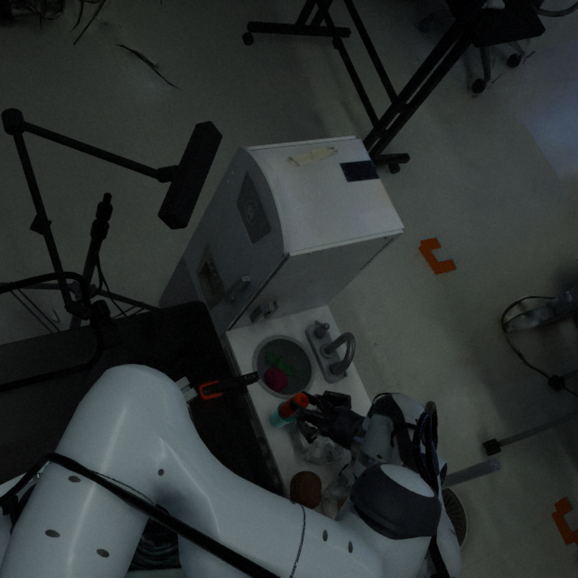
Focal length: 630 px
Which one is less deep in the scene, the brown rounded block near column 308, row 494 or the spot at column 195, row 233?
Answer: the brown rounded block near column 308, row 494
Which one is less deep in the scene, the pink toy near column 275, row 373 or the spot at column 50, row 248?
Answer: the spot at column 50, row 248
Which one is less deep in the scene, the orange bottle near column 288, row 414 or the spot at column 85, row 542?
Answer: the spot at column 85, row 542
